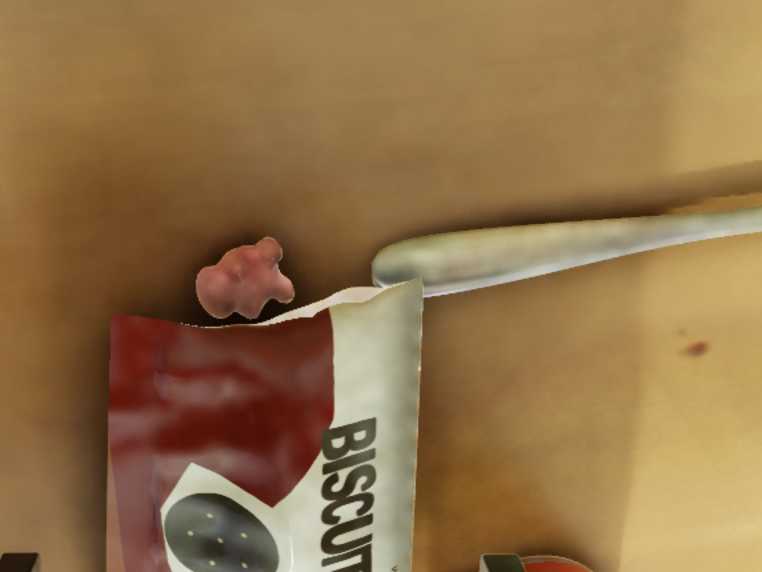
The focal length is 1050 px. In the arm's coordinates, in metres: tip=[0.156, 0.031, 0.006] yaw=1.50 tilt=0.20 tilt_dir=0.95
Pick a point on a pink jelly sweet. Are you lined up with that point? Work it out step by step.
Pink jelly sweet: pixel (244, 278)
Going straight down, the gripper lands at: (257, 554)
Offset right in the image ≈ 0.001 m
Offset up in the image ≈ 0.053 m
Image right, in the arm's axes = (cos(yaw), sin(yaw)) = (cos(1.50), sin(1.50)) = (0.071, 0.997)
Image up, in the arm's axes = (-sin(yaw), cos(yaw)) = (-0.997, 0.071)
Move = offset right * image right + offset up * image up = 0.001 * (0.071, 0.997) + 0.053 * (-0.997, 0.071) = (-0.053, 0.005) m
Target = tip + move = (0.156, 0.031) + (-0.053, 0.005) = (0.103, 0.036) m
Length of the move = sqrt((-0.053)^2 + 0.005^2) = 0.053 m
Lined up (within 0.02 m)? 0.053 >= 0.02, so no
